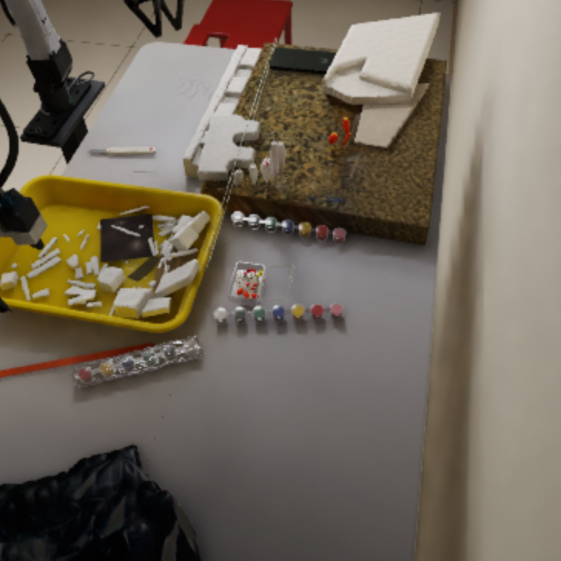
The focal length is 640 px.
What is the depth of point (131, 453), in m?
0.897
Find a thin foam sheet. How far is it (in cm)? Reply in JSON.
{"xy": [387, 125], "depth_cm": 126.2}
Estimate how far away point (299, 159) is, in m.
1.225
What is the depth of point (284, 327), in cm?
104.0
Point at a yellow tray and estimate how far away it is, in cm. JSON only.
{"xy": [62, 201], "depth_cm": 123.3}
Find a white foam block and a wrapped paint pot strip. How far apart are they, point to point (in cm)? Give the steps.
White foam block: at (358, 67), depth ~ 135.9 cm
Wrapped paint pot strip: at (147, 359), depth ~ 98.5 cm
Gap in the image plane ~ 68.1 cm
Depth gap = 135.9 - 98.5 = 37.4 cm
Distance = sqrt(gap in the image plane**2 + depth gap**2) = sqrt(68.1**2 + 37.4**2) = 77.7 cm
